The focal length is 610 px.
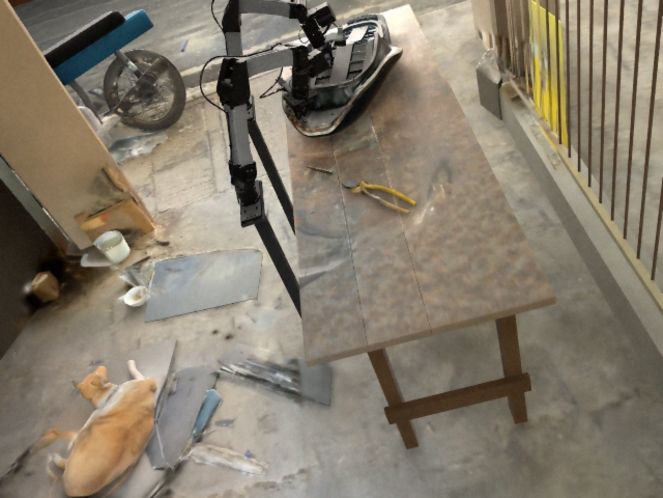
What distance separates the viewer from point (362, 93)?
2.081 metres

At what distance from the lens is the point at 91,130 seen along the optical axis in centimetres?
315.3

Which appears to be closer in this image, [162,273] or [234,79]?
[234,79]

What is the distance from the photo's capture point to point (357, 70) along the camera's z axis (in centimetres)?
229.5

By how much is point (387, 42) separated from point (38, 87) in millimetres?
1714

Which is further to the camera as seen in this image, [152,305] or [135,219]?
[135,219]

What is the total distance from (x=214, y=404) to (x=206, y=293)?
26.30 inches

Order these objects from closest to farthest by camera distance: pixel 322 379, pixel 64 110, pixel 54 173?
pixel 322 379
pixel 64 110
pixel 54 173

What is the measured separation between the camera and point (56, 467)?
2.514 m

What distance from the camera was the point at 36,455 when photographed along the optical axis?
101.68 inches

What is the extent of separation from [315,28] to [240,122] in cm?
61.0

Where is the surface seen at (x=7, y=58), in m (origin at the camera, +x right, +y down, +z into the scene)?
(-1.502, -0.882, 2.834)

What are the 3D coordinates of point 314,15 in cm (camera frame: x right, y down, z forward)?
(-6.2, -85.2, 222.7)

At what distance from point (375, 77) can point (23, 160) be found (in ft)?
6.693

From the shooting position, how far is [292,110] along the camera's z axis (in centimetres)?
217.3

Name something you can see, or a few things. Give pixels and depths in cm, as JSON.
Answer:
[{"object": "off-white strip", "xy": [229, 461], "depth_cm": 234.2}, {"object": "white tub", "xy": [116, 253], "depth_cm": 336.9}, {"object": "light blue scrap", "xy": [205, 416], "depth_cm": 249.9}, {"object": "grey floor mat", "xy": [174, 284], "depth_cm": 314.2}]

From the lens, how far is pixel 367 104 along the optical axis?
2.127 meters

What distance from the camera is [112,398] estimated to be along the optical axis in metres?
2.519
